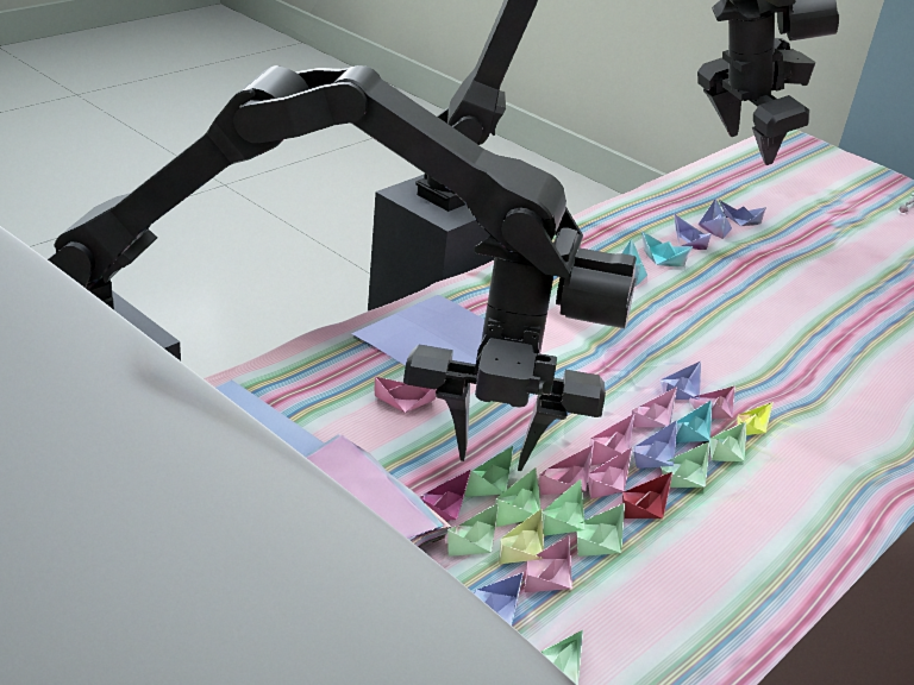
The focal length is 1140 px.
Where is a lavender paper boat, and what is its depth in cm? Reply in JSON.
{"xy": [649, 451], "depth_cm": 112.6}
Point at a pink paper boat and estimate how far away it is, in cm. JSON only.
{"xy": [558, 564], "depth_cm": 98.8}
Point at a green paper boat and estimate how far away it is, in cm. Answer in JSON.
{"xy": [487, 473], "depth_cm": 108.9}
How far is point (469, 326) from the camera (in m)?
1.316
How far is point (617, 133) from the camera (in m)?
2.632
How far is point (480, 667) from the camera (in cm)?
54.1
